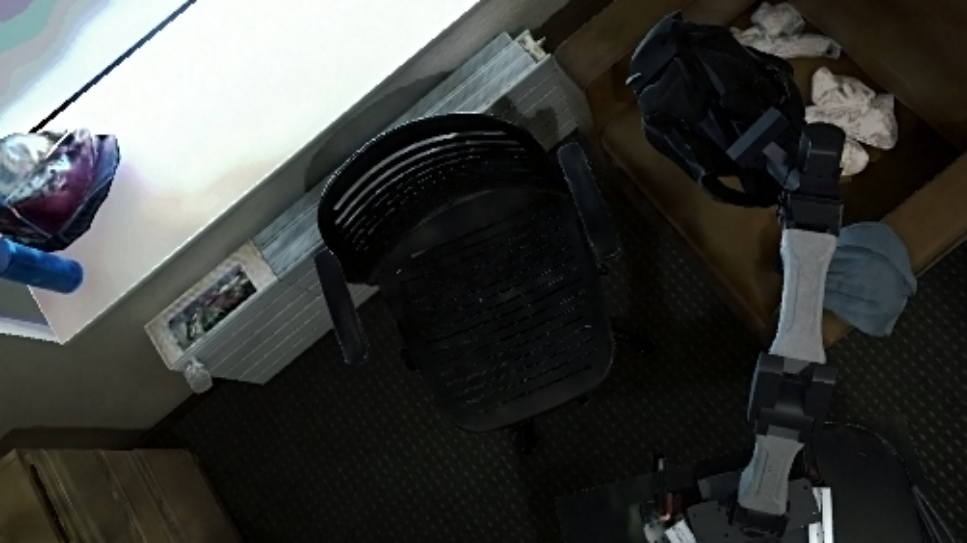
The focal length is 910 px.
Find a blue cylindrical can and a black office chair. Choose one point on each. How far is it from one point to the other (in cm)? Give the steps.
Blue cylindrical can: at (31, 266), depth ~ 172.9 cm
Black office chair: at (372, 264), depth ~ 189.2 cm
Difference across the image ~ 62.8 cm
Depth difference = 189.2 - 172.9 = 16.3 cm
Distance = sqrt(difference across the image**2 + depth difference**2) = sqrt(62.8**2 + 16.3**2) = 64.9 cm
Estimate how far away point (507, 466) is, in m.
2.337
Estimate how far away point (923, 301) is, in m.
2.222
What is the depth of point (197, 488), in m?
2.354
